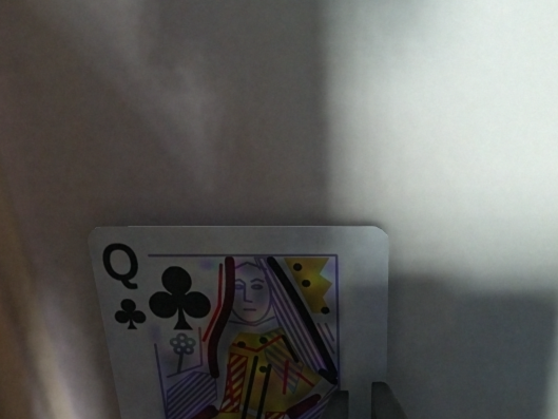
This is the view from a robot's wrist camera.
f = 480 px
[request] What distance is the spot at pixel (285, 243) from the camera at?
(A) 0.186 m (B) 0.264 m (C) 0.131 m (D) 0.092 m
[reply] (D) 0.092 m
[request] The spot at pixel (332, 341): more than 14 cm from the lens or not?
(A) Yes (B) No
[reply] (B) No
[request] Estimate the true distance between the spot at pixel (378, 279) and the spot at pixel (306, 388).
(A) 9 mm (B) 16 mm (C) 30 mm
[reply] (C) 30 mm
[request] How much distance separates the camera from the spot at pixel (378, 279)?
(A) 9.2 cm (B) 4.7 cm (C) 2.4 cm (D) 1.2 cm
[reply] (A) 9.2 cm
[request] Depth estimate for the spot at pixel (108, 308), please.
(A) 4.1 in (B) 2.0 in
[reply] (A) 4.1 in
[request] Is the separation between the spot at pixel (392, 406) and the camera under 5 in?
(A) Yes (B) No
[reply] (A) Yes
